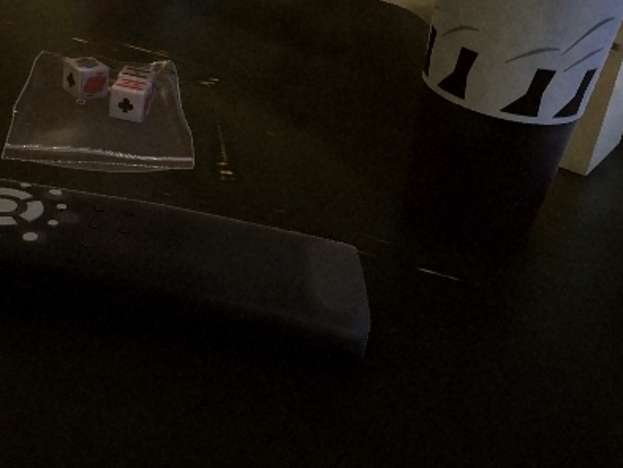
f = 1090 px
**Check the photo: how much farther is the spot at pixel column 334, row 73 than the spot at pixel column 438, row 87, in m? Reply in plain English.**
The spot at pixel column 334, row 73 is farther by 0.182m.

**What is the distance between the camera and the spot at pixel column 513, row 65, in m? Reply in plain English.**
Maybe 0.421m.

**Distance of the spot at pixel column 516, row 68 from the lens, in m? Reply in plain English.**
Roughly 0.421m from the viewpoint.

**Using depth, how far is the spot at pixel column 513, row 65 from the spot at pixel column 263, row 57, in m? Reply in plain English.**
About 0.238m apart.

**Depth of the spot at pixel column 154, row 328 from the viewer, in m? Reply in plain English.**
0.367m from the camera.

**Let me know the depth of the spot at pixel column 614, row 19. Use m. Reply in plain English.**
Maybe 0.420m.

